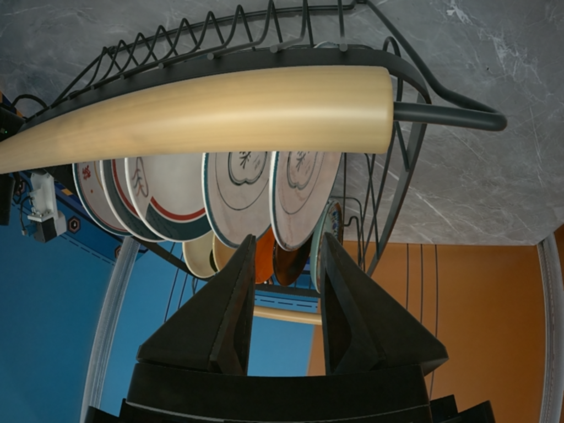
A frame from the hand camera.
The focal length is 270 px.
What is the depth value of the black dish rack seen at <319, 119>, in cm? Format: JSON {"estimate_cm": 5.2}
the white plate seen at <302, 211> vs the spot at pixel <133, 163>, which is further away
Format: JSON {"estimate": "white plate seen at <302, 211>"}
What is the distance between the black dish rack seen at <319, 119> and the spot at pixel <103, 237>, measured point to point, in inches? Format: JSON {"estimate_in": 32.5}
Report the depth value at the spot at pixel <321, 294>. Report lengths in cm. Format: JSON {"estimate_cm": 12.1}
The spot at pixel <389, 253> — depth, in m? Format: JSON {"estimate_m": 0.605}
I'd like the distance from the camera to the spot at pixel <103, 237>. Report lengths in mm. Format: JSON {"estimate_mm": 676}
